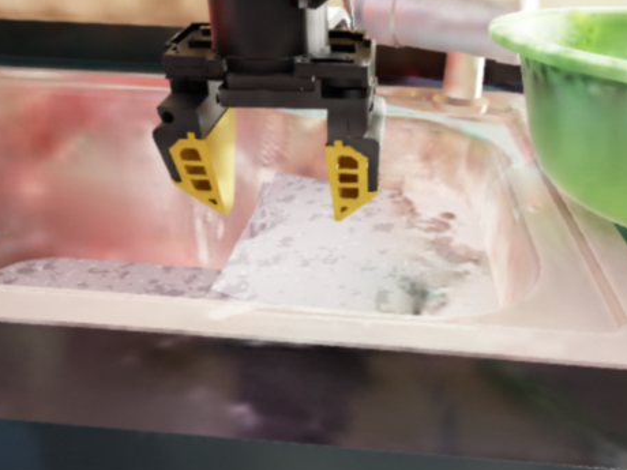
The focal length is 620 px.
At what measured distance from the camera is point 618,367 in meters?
0.219

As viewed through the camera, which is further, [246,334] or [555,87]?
[555,87]

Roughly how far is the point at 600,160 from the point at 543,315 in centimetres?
8.5

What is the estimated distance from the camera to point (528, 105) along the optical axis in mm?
343

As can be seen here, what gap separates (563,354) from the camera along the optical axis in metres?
0.224

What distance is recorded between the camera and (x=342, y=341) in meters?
0.233

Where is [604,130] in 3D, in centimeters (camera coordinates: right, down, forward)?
(13.3, -4.8, 27.7)

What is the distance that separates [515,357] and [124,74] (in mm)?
529

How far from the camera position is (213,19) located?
0.959ft

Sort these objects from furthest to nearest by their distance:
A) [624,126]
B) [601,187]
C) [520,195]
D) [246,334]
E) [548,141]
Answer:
[520,195], [548,141], [601,187], [624,126], [246,334]

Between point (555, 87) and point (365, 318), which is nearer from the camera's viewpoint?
point (365, 318)

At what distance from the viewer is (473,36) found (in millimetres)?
506

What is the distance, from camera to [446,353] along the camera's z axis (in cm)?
22.8

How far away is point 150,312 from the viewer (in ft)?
0.824

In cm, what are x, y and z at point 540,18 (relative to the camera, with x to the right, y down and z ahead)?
(14.6, -14.0, 39.3)

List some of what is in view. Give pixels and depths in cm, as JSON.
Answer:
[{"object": "sink", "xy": [588, 285], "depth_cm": 28.1}, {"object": "green basket", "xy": [619, 112], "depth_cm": 26.6}]

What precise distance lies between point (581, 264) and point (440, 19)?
29.3 centimetres

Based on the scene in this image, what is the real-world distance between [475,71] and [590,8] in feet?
0.416
